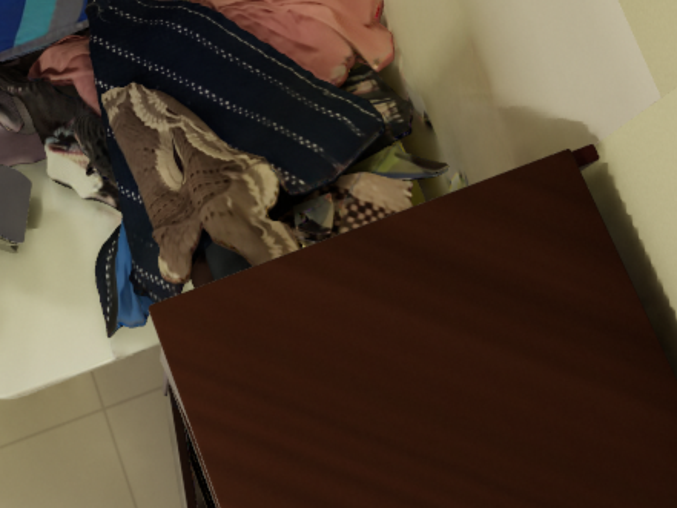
Checking: how far is the salmon pink cloth at (297, 13) from the point at (449, 89)?
(1) 0.08 meters (2) 0.15 meters (3) 0.05 meters (4) 0.26 meters
=> 4
Which sits in front relative to the camera, the salmon pink cloth at (297, 13) or the point at (418, 502)?
(1) the point at (418, 502) (2) the salmon pink cloth at (297, 13)
=> 1
Any idea how far the point at (249, 462) is from the point at (418, 502)?
(1) 0.15 meters (2) 0.08 meters
=> 1
Of the point at (249, 462) and the point at (56, 169), which is a longer way from the camera?
(1) the point at (56, 169) (2) the point at (249, 462)
=> 1
How far away does the point at (449, 89) sit from the point where this was shot?
(1) 1.58 meters (2) 3.10 meters
=> 1
What's the straight distance from the point at (56, 169) over to the point at (530, 224)?
(1) 0.81 meters (2) 1.50 meters
=> 1
Can you tell how far the point at (530, 224) is from the camera?
(1) 1.13 meters (2) 2.81 meters (3) 1.78 meters
=> 1
From this vantage point, how far off is the point at (82, 217)?
(1) 1.71 meters (2) 0.92 meters
=> 1
